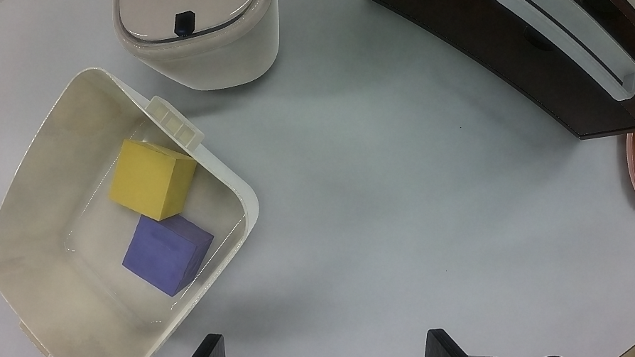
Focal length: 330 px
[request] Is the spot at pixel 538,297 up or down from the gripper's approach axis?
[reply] Down.
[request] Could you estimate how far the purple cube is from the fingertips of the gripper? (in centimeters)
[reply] 20.9 cm.
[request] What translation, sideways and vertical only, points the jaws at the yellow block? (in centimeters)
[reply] Left 16.5 cm, up 7.9 cm.
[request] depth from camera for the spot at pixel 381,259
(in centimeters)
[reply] 34.1 cm.
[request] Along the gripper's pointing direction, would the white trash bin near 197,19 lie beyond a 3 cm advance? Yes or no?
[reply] Yes.
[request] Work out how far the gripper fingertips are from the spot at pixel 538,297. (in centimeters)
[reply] 37.3 cm.
